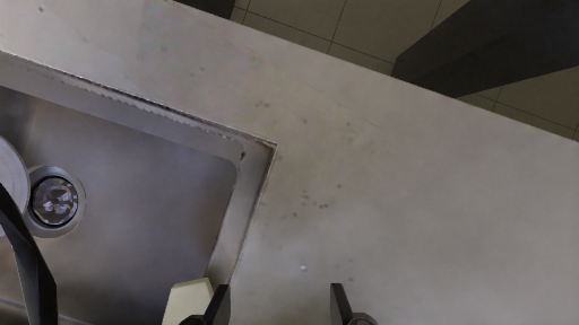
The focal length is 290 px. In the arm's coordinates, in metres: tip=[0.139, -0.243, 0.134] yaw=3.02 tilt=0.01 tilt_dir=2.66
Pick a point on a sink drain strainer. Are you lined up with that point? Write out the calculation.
Sink drain strainer: at (62, 209)
Going straight down, the gripper lands at: (281, 265)
Error right in the picture ≈ -0.341 m
Error up in the picture ≈ -0.010 m, after correcting for the viewing angle (in raw pixels, the point is above the landing spot)
Picture right, in the arm's axes = (cos(yaw), sin(yaw)) = (cos(3.02), sin(3.02)) = (-0.993, 0.121)
Picture up, in the arm's axes = (-sin(yaw), cos(yaw)) = (-0.121, -0.993)
Move = error right × picture right + error up × picture up = -0.341 × (-0.993, 0.121) + (-0.010) × (-0.121, -0.993) = (0.340, -0.031) m
Target = tip + move = (0.139, -0.243) + (0.340, -0.031) = (0.479, -0.274) m
Distance to move = √(0.340² + (-0.031)²) = 0.341 m
Lined up (within 0.02 m)? 0.341 ≥ 0.02, so no
